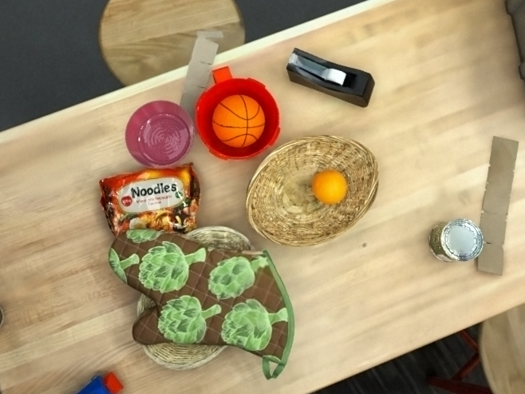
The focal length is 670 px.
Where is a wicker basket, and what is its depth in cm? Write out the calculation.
Position in the image: (294, 186)
Edge pixels: (255, 171), (366, 209)
Apparent span = √((366 - 255)² + (209 - 171)²) = 117 px
Physical span ≈ 19.0 cm
Depth = focal length × physical span / apparent span = 670 × 19.0 / 117 = 108.8 cm
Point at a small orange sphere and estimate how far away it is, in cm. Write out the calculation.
Position in the image: (323, 184)
Edge pixels: (312, 187), (347, 187)
Apparent span = 347 - 312 = 35 px
Physical span ≈ 5.8 cm
Depth = focal length × physical span / apparent span = 670 × 5.8 / 35 = 111.0 cm
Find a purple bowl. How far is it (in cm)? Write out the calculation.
Position in the image: (168, 143)
Edge pixels: (125, 134), (194, 134)
Apparent span = 194 - 125 = 69 px
Physical span ≈ 11.7 cm
Depth = focal length × physical span / apparent span = 670 × 11.7 / 69 = 113.6 cm
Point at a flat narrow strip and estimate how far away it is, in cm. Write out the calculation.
Position in the image: (502, 169)
Edge pixels: (488, 272), (504, 138)
Apparent span = √((504 - 488)² + (272 - 138)²) = 135 px
Physical span ≈ 23.6 cm
Depth = focal length × physical span / apparent span = 670 × 23.6 / 135 = 117.1 cm
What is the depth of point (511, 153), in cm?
117.7
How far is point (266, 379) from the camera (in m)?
1.084
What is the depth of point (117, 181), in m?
1.120
